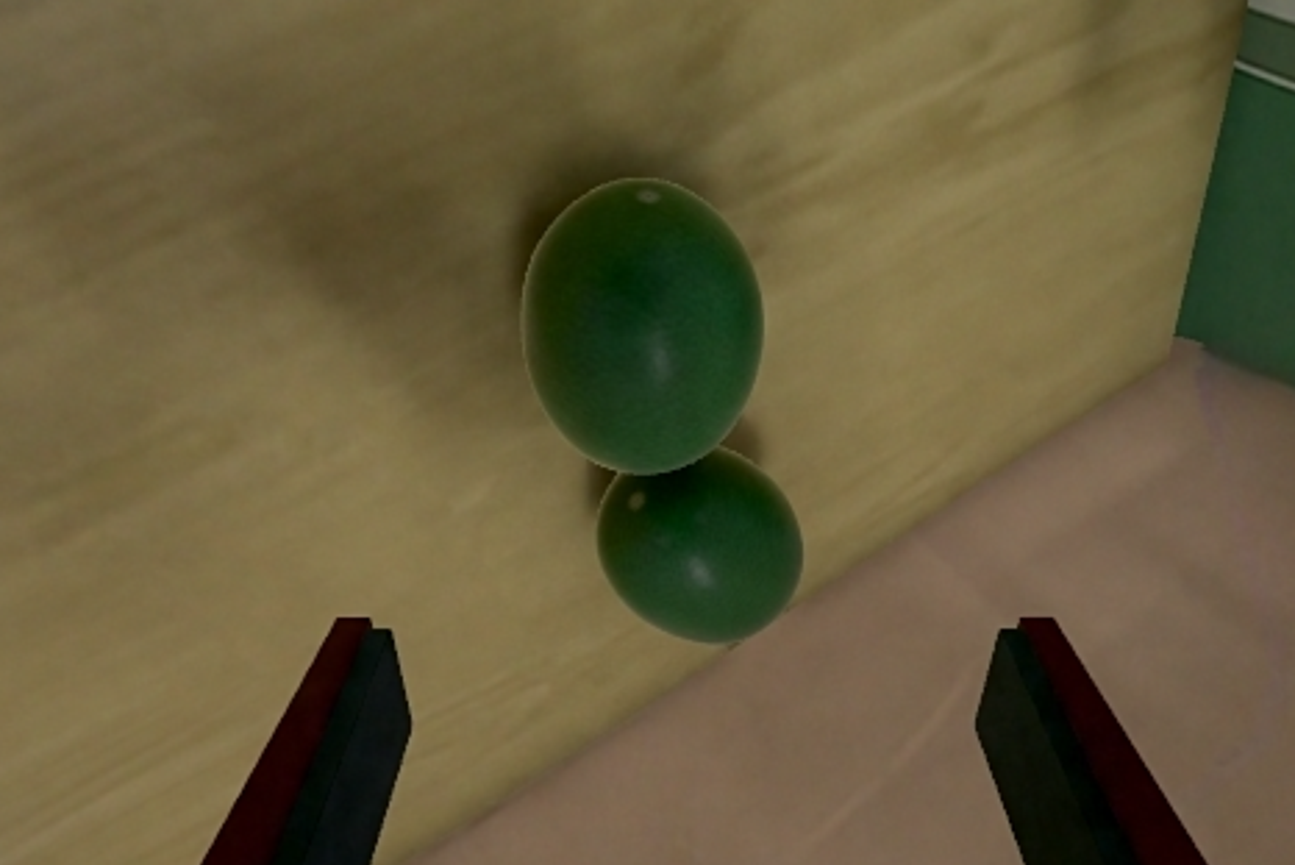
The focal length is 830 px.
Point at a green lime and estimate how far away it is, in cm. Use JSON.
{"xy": [657, 304], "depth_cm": 16.5}
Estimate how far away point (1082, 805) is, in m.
0.085
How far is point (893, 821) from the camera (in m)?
0.280
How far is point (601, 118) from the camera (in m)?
0.195
